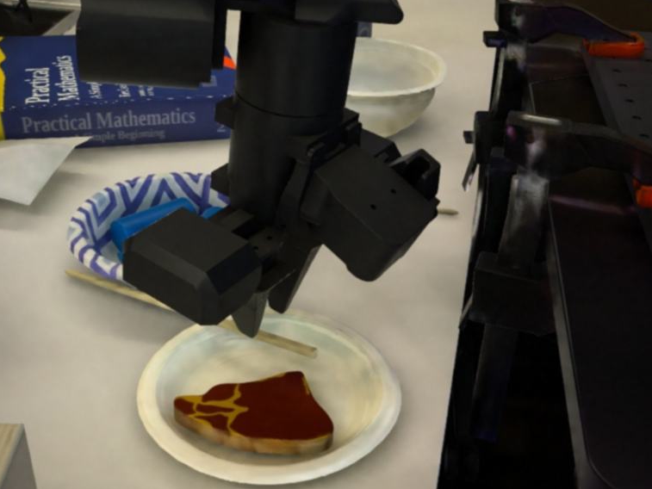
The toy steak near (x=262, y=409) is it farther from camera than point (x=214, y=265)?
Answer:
Yep.
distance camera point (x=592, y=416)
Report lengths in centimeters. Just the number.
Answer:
31.9
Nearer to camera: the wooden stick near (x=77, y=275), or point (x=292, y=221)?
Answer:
point (x=292, y=221)
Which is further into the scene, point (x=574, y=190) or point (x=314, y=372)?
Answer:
point (x=314, y=372)
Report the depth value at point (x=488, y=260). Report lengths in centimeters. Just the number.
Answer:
48.4
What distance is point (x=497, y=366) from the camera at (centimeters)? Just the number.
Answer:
51.4
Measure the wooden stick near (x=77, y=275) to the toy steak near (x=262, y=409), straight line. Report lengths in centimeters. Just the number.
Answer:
19.8
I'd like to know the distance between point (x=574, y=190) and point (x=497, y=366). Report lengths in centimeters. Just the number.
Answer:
11.5
